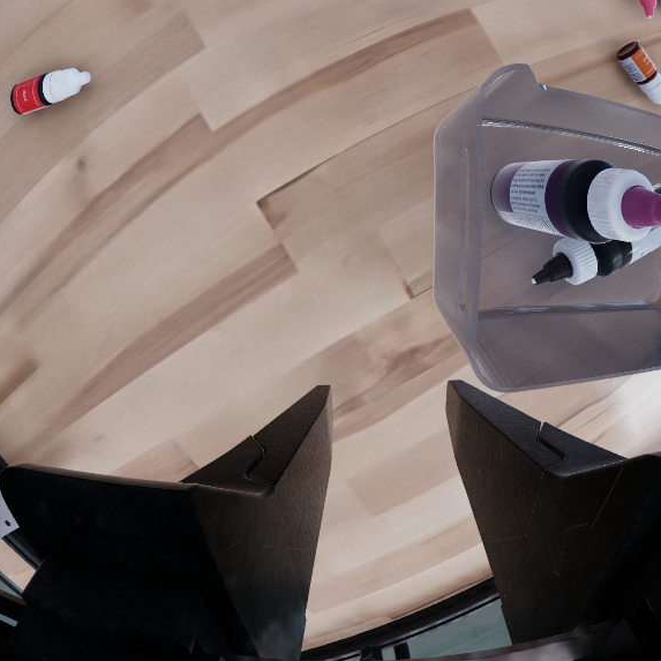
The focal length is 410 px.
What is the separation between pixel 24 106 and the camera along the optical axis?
16.0cm

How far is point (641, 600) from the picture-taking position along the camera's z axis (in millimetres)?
31

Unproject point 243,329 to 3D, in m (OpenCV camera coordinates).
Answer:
(-0.048, -0.001, 0.226)

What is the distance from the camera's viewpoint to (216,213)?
204mm

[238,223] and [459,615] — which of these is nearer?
[238,223]

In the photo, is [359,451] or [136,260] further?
[359,451]

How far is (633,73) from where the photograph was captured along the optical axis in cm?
16.9

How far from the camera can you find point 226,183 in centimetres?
19.9

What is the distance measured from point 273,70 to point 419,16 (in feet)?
0.274

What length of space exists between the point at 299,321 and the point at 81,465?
197 millimetres

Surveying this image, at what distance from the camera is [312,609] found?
31.7 cm

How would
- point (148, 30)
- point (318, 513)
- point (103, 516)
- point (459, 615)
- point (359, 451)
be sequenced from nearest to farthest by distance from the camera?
point (103, 516) → point (318, 513) → point (148, 30) → point (359, 451) → point (459, 615)

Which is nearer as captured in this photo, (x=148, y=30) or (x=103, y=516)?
(x=103, y=516)

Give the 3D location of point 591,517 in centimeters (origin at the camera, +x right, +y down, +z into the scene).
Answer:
(3.2, 2.3, 4.0)

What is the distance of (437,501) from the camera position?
27.7cm

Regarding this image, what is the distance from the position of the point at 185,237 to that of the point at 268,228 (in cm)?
4.5

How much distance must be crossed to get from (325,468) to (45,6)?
291 millimetres

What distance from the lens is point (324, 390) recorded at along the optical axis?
9.9 cm

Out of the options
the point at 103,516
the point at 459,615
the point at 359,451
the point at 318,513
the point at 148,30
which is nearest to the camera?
the point at 103,516

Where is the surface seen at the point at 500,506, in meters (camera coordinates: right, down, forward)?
(0.032, 0.034, 0.068)

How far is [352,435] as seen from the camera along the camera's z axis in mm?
252

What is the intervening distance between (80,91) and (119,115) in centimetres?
3.3

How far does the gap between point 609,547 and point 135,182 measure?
235mm
